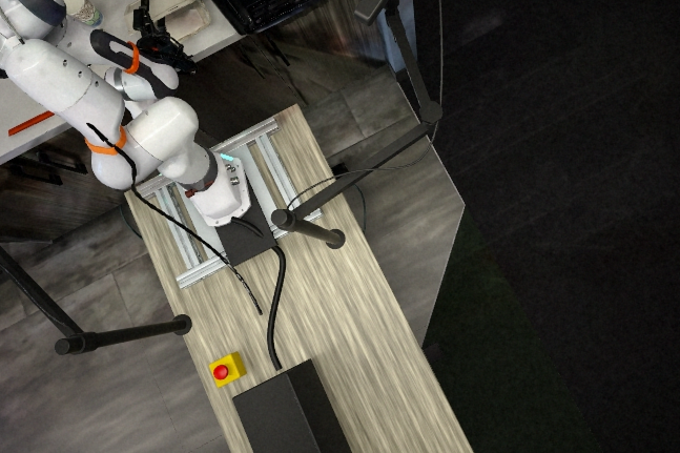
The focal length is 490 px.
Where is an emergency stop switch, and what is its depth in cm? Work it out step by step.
Position in the image: (225, 371)
Edges: (213, 376), (242, 361)
Size in the image = √((242 − 213)² + (376 − 361)²) = 33 px
True size ≈ 8.8 cm
Distance from the camera = focal length × true size ÷ size in the image = 490 × 8.8 ÷ 33 = 130.7 cm
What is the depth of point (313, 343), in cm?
138.0
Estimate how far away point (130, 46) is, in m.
1.148
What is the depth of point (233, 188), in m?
1.370
